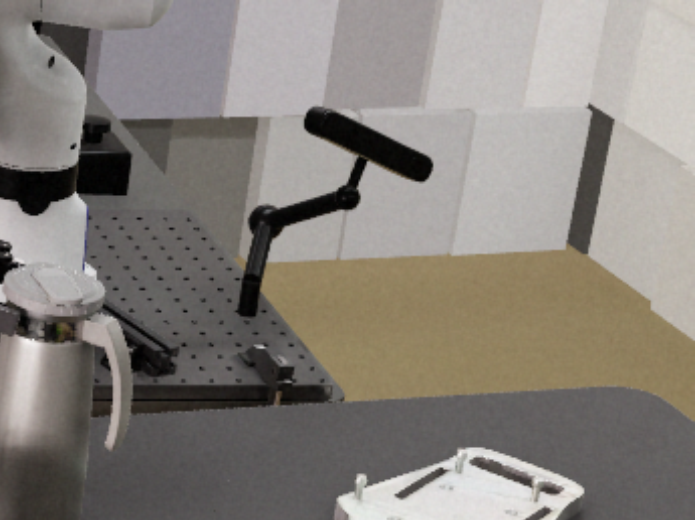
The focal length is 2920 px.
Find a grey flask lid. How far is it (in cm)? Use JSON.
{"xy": [45, 289], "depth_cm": 247.1}
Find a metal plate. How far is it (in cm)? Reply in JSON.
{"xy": [498, 504], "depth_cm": 271.3}
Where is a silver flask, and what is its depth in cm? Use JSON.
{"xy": [55, 412], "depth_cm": 250.0}
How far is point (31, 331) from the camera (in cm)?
247.6
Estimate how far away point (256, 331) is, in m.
3.085
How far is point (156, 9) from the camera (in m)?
2.842
